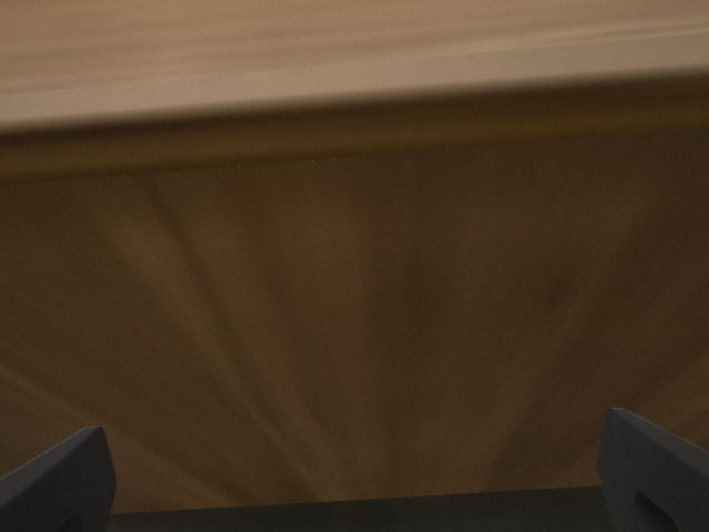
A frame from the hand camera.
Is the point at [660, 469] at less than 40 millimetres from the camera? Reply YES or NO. NO
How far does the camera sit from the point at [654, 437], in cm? 9.8 centimetres
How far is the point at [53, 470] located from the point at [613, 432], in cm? 9.1 centimetres
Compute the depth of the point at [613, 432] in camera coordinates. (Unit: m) 0.111 metres
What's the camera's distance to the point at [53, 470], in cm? 9.3 centimetres
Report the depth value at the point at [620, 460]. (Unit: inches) 4.2 inches
